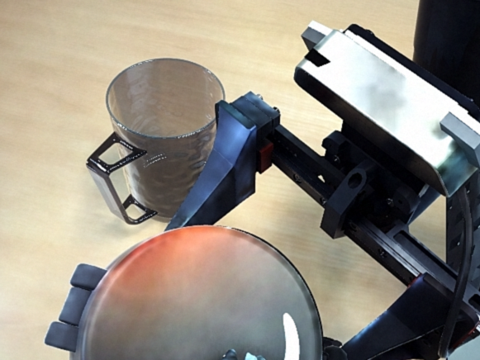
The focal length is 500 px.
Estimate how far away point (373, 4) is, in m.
0.591
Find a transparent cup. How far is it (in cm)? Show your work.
Position in the image: (149, 95)
Edge pixels: (129, 224), (177, 58)
Span in the image = √((177 − 129)² + (224 − 58)²) = 173 px
Physical span ≈ 12.3 cm
Distance from the camera = focal length × physical span / span in the image = 500 × 12.3 / 173 = 35.5 cm
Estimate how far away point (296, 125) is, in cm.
46.1
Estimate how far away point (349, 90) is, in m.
0.179
